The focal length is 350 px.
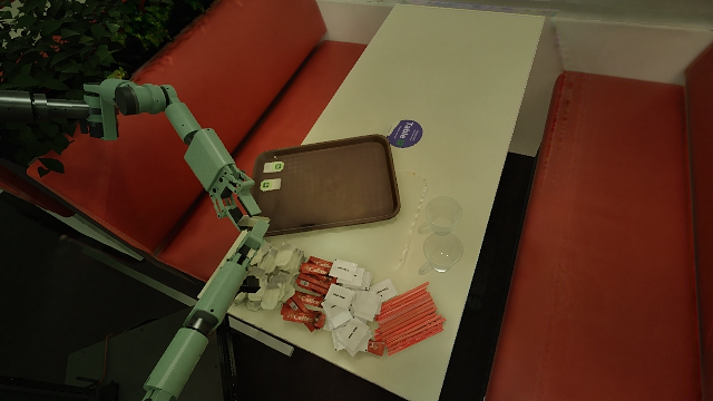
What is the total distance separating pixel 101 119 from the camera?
907 millimetres

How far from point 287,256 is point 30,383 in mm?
869

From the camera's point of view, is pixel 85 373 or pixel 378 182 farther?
pixel 85 373

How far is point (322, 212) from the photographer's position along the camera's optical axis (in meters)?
0.944

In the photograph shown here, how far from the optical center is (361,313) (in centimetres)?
74.6

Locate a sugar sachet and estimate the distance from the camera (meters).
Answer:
[389,290], 0.796 meters

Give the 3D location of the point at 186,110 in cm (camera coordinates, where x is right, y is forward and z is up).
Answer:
(-36.3, 74.1, 19.2)

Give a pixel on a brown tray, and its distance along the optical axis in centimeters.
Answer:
[306, 195], 98.4 centimeters

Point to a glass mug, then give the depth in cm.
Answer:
(443, 256), 81.9 cm

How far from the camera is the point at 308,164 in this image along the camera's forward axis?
1.049 metres

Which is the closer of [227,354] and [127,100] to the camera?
[127,100]

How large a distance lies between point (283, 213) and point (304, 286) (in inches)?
9.24

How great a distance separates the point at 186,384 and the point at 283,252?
2.513ft

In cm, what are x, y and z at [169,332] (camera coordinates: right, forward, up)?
(-71.8, 133.6, -50.8)

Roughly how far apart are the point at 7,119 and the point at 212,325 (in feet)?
2.435

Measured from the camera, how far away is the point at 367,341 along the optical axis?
0.718 metres

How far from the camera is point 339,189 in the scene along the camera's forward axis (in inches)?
38.53

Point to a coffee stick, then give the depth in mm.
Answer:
(308, 320), 758 mm

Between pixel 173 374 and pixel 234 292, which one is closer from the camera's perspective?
pixel 173 374

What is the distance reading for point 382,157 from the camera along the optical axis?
1.023 m

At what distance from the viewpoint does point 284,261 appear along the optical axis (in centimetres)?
83.4
